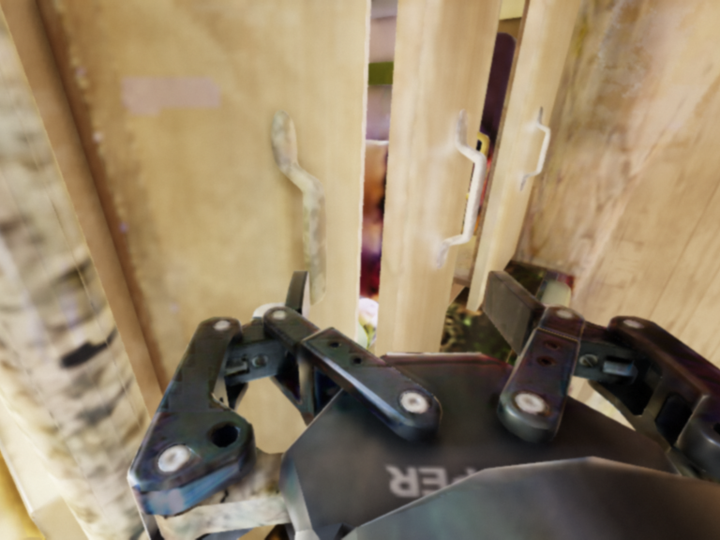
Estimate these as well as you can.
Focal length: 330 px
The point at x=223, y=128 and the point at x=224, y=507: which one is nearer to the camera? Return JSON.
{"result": "point at x=224, y=507"}
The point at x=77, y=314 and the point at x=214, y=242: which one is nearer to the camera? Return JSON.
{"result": "point at x=77, y=314"}
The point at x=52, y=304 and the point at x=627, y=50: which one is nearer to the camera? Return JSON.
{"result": "point at x=52, y=304"}
